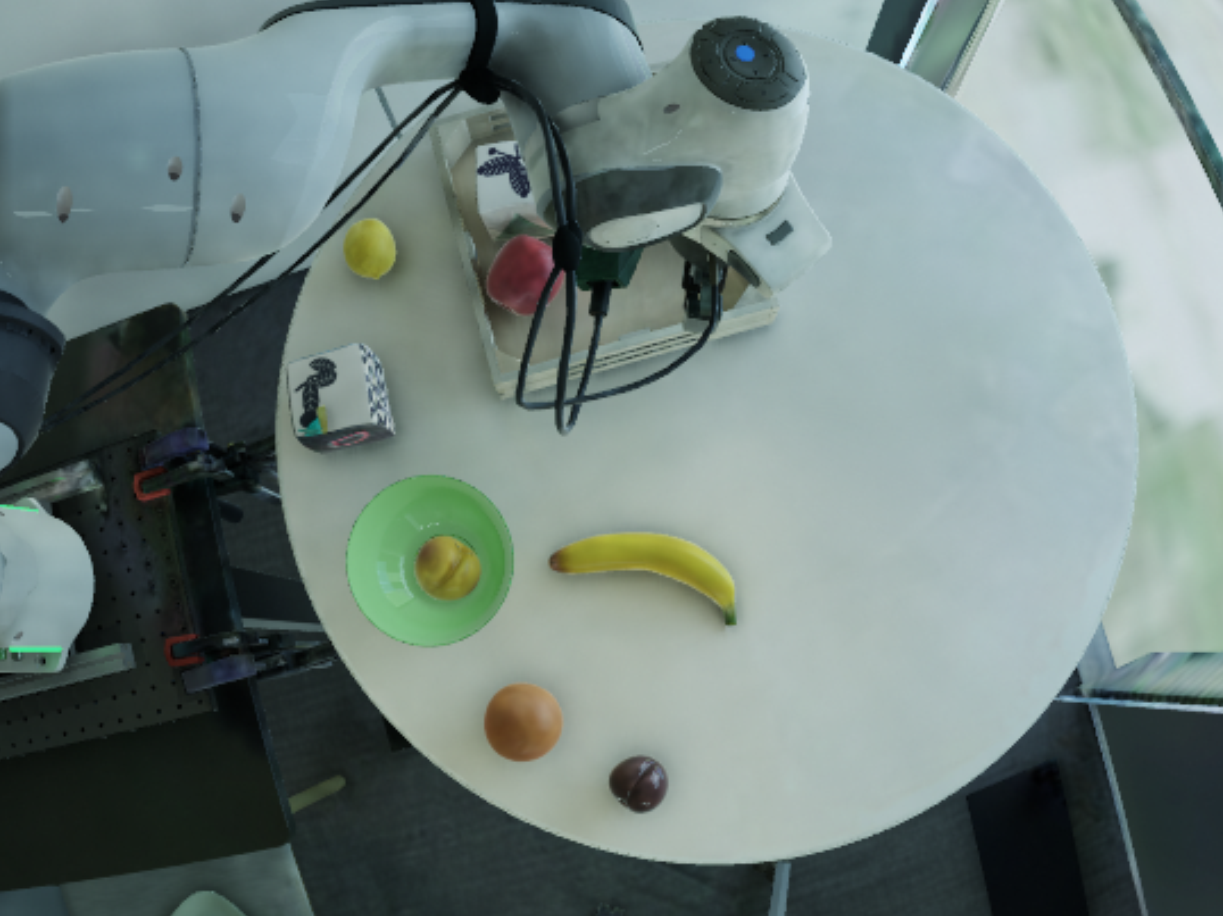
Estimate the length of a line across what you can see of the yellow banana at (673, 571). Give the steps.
Actual span ≈ 15.3 cm
Edges: (575, 542), (733, 590)
Span in pixels = sqrt((733 - 575)^2 + (590 - 542)^2) = 165 px
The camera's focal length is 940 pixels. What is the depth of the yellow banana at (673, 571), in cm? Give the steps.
Distance = focal length * actual span / span in pixels = 940 * 15.3 / 165 = 87.2 cm
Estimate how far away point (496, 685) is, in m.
0.872
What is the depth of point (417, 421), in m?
0.922
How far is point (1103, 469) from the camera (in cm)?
91.3
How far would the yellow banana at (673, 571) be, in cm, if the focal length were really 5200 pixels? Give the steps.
Distance = focal length * actual span / span in pixels = 5200 * 15.3 / 165 = 482.2 cm
